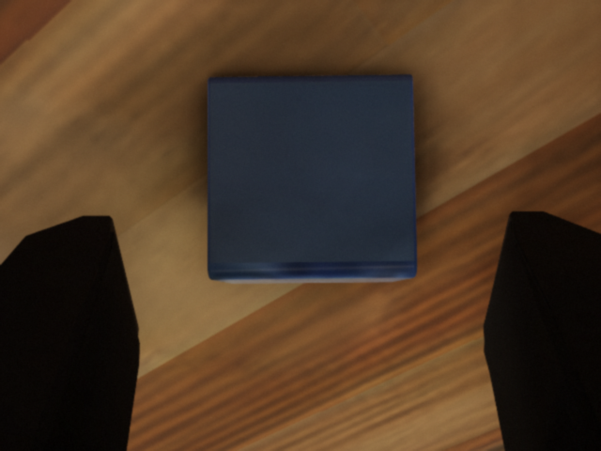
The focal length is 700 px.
The picture puts the blue block at (329,197) at a depth of 9.6cm.
The spot at (512,198) is at a depth of 11.2cm.
The scene depth at the spot at (353,314) is 13.0cm.
A straight line from the spot at (31,237) to the blue block at (329,197) would be 3.9cm long.
The direct distance between the spot at (543,101) and the spot at (512,198) works out to 1.8cm.
